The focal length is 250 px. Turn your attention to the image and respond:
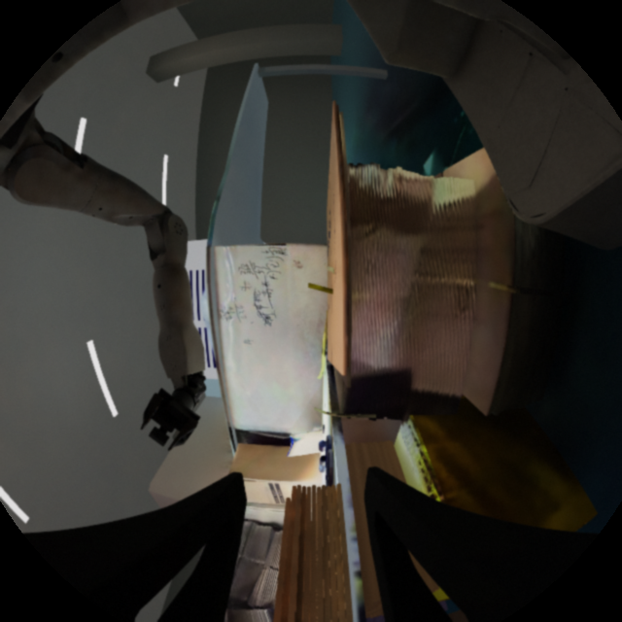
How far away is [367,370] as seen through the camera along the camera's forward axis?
1.356 feet

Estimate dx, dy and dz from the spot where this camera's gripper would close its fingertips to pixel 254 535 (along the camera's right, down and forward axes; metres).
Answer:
(-0.236, 0.883, 0.671)

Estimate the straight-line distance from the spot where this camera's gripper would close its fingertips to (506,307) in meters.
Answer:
0.369

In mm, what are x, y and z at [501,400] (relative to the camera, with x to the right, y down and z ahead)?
(318, 150, 315)

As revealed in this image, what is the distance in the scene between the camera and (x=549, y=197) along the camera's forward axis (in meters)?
0.136

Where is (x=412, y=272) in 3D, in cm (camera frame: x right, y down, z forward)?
(16.0, -6.1, 37.1)

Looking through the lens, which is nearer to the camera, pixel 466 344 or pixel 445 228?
pixel 445 228

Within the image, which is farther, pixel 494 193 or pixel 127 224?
pixel 127 224

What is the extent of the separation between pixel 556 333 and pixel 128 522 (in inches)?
22.42

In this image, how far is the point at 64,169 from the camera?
0.234 m

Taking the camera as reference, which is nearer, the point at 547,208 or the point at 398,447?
the point at 547,208

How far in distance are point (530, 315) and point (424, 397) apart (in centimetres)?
23.9

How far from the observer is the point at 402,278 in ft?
1.232

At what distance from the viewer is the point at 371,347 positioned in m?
0.404

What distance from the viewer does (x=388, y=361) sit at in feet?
1.333

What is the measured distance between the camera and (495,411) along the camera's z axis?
1.043ft

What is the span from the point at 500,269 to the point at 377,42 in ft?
1.236

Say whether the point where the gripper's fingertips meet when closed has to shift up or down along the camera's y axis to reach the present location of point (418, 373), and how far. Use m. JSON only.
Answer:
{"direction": "down", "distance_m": 0.055}

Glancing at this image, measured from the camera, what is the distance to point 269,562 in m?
0.621

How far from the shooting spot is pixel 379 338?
0.400m

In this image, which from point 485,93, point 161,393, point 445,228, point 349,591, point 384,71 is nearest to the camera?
point 349,591

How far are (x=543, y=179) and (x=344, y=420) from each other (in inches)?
23.26

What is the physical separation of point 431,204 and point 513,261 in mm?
156

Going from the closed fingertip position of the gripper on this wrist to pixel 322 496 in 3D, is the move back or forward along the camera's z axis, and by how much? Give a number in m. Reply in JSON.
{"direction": "forward", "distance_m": 0.167}

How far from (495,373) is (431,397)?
0.134 meters

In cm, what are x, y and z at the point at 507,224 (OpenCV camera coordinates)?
(28.5, -12.6, 27.0)

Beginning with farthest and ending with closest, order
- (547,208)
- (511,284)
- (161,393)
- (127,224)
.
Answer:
1. (127,224)
2. (161,393)
3. (511,284)
4. (547,208)
